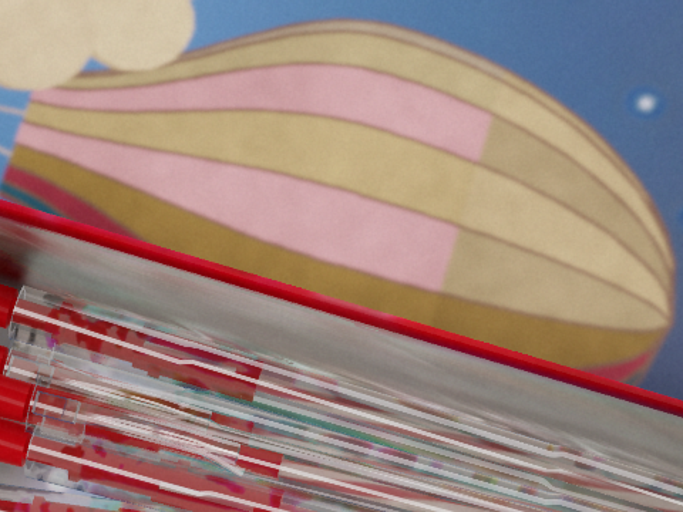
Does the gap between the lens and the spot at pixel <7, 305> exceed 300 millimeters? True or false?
true
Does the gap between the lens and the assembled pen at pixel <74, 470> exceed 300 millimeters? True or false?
true
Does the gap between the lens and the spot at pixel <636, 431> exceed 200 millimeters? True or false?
true
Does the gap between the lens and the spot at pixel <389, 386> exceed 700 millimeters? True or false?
false
